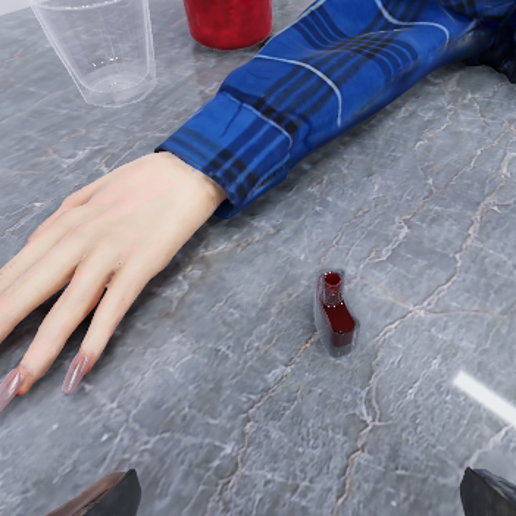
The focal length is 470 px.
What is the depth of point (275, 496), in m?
0.199
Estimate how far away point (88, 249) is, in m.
0.248
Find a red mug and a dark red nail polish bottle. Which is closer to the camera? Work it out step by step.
Red mug: at (212, 3), depth ≈ 41.4 cm
Dark red nail polish bottle: at (331, 312), depth ≈ 22.7 cm
Depths: 22.7 < 41.4
Closer: dark red nail polish bottle
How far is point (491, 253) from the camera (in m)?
0.283
